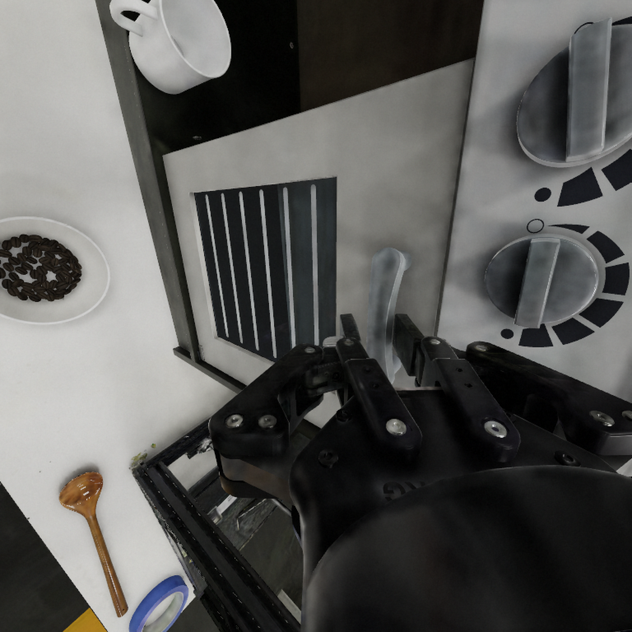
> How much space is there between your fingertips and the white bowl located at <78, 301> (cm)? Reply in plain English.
From the fingertips, the distance to the white bowl located at <78, 301> comes to 37.6cm.
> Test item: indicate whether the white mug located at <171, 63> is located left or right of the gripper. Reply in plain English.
The side of the gripper that the white mug located at <171, 63> is on is the left.
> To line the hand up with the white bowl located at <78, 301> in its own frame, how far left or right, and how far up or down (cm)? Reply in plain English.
The sideways and vertical offset from the gripper's axis to the white bowl located at <78, 301> is 33.6cm to the left and 4.1cm down.
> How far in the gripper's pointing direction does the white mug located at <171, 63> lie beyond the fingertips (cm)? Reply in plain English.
Moving straight along its axis, the tool tip reaches the level of the white mug located at <171, 63> after 18.5cm.
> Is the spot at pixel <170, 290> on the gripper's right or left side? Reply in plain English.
The spot at pixel <170, 290> lies to the gripper's left.
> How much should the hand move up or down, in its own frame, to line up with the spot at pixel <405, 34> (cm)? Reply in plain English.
The gripper's vertical error to the spot at pixel <405, 34>, expressed in its own frame, is 27.9cm up.
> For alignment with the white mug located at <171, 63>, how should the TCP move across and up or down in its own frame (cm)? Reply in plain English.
The sideways and vertical offset from the gripper's axis to the white mug located at <171, 63> is 17.9cm to the left and 20.1cm up.
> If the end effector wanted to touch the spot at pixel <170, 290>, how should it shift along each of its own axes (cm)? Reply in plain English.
Measured from the fingertips in gripper coordinates, the spot at pixel <170, 290> lies 26.6cm to the left, 5.3cm down and 25.3cm forward.
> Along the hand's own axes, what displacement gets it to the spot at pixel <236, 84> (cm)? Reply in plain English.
The fingertips will meet the spot at pixel <236, 84> after a gripper-frame move of 15.0cm to the left, 23.0cm up and 32.3cm forward.
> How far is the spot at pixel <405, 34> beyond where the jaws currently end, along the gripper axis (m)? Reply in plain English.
Projected onto the approach axis, the distance from the fingertips to the spot at pixel <405, 34> comes to 0.314m.
